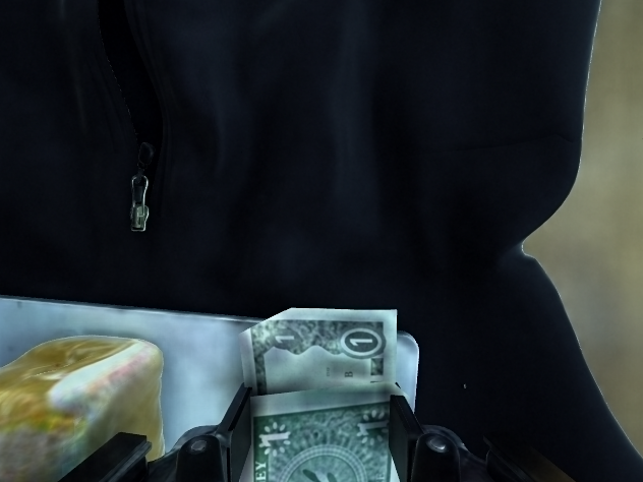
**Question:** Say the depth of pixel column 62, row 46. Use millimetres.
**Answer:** About 146 mm from the camera.

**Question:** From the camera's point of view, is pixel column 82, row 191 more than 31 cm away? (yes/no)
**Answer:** no

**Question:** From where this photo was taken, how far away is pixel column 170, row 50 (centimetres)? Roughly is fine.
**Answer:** It's about 13 cm away.

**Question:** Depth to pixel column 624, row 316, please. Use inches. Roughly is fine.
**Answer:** It's roughly 6 in from the lens.

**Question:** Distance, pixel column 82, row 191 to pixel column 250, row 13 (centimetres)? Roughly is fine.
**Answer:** Roughly 13 cm in a straight line.

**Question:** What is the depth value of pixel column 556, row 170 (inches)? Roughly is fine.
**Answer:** The depth is 4 in.

